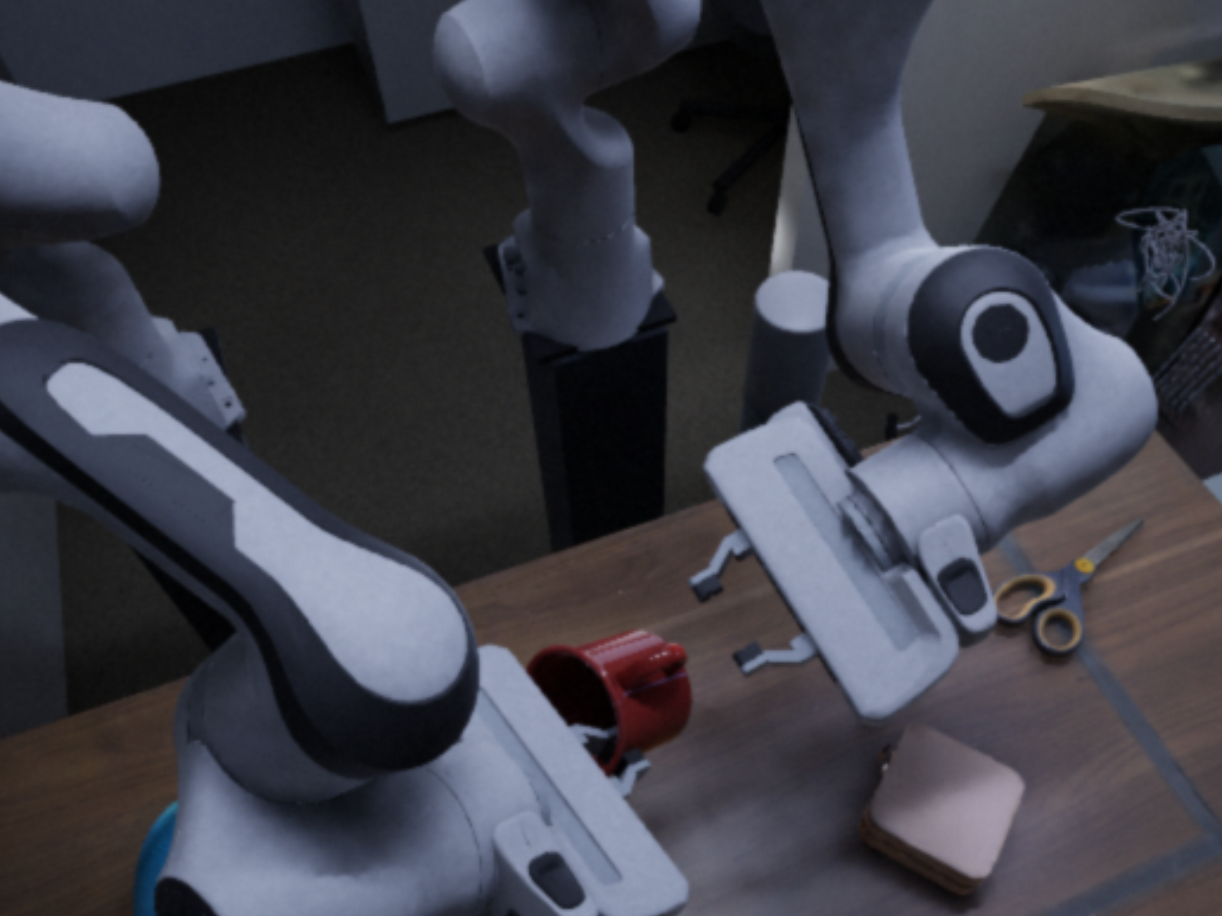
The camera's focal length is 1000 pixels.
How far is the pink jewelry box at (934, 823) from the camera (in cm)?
79.3
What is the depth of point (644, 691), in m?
0.647
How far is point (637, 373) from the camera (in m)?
1.191
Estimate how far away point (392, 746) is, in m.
0.419
